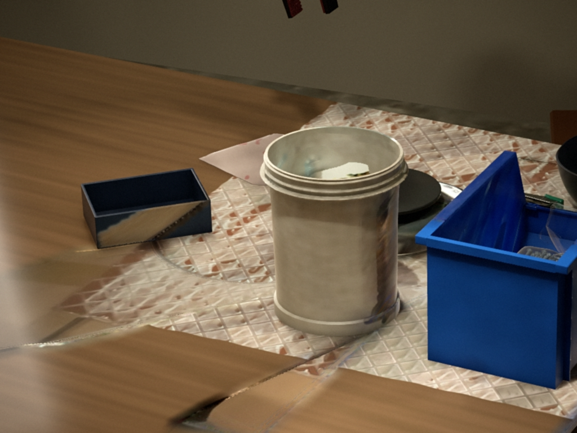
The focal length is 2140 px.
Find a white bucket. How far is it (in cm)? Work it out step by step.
Pixel: (348, 182)
Edges: (334, 126), (334, 335)
Size in the image = 335 - 126 = 209 px
Real size ≈ 21.5 cm
Distance = focal length * real size / size in the image = 2140 * 21.5 / 209 = 220.1 cm
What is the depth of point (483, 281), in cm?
203.9
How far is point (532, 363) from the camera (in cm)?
205.1
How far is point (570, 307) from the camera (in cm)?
202.7
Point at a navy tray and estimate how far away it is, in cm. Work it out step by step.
Pixel: (156, 202)
Edges: (84, 217), (210, 199)
Size in the image = sqrt((210 - 84)^2 + (217 - 199)^2) = 127 px
Real size ≈ 14.5 cm
Distance = focal length * real size / size in the image = 2140 * 14.5 / 127 = 244.3 cm
